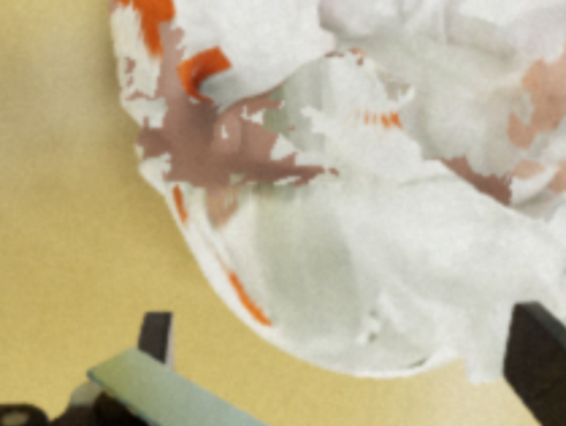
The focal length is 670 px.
What is the depth value of the spot at pixel (331, 69), in mm? Say it as you would aloud.
Two hundred eight millimetres

Looking at this photo, what's the depth of the spot at pixel (310, 156), in mm? Say it as you would aloud.
Two hundred fifteen millimetres

In this picture, how far from the camera is the spot at pixel (307, 39), in mm? Say it as you would aloud.
Two hundred seventy-five millimetres

Quick one: depth of the spot at pixel (25, 234), in mm? Say it as you would aloud.
Three hundred twenty-two millimetres

I want to know how far the spot at pixel (261, 147) is from the camera. I need it in mm. Say it as you would aloud.
Two hundred thirty millimetres

